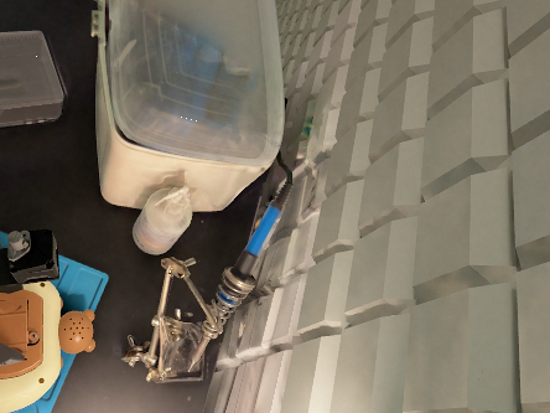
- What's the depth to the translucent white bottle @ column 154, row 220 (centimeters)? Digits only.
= 46.8
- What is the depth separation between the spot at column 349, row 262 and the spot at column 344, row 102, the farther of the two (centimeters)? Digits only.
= 16.2
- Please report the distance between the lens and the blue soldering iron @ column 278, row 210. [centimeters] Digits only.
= 45.6
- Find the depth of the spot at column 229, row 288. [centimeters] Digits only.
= 46.1
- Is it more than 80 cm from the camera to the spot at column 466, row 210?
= No.
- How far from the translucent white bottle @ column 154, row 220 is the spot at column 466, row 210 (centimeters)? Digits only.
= 27.5
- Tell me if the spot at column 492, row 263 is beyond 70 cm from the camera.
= No.
